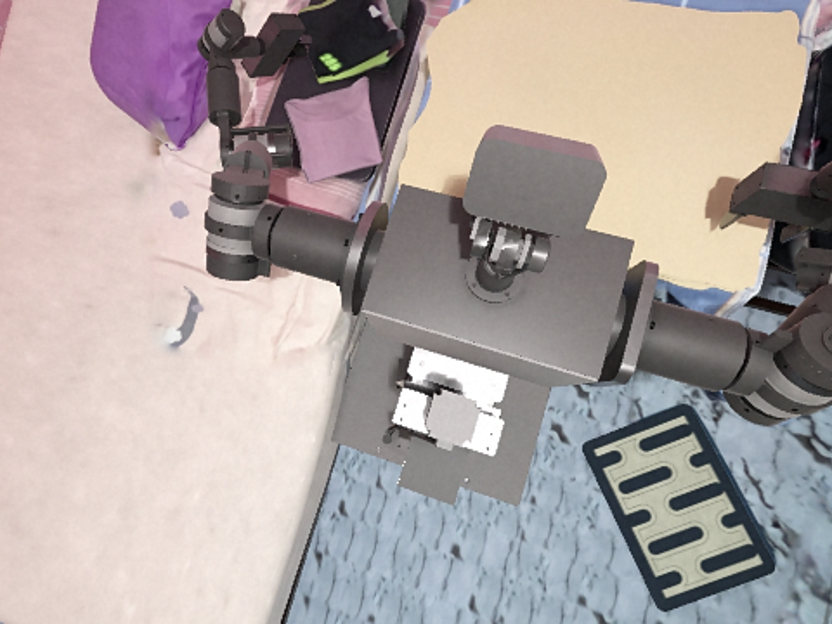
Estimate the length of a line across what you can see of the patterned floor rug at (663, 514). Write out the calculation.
Real span: about 36.2 cm
Edge pixels: (622, 534), (731, 482)
Apparent span = sqrt((731 - 622)^2 + (534 - 482)^2) = 121 px
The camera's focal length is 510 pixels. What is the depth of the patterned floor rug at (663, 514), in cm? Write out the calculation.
Depth = focal length * real span / apparent span = 510 * 36.2 / 121 = 152.6 cm
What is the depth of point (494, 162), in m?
0.437
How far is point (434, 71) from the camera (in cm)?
110.6
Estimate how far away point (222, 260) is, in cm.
75.9
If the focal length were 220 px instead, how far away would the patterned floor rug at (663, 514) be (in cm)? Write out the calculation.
Depth = focal length * real span / apparent span = 220 * 36.2 / 121 = 65.8 cm
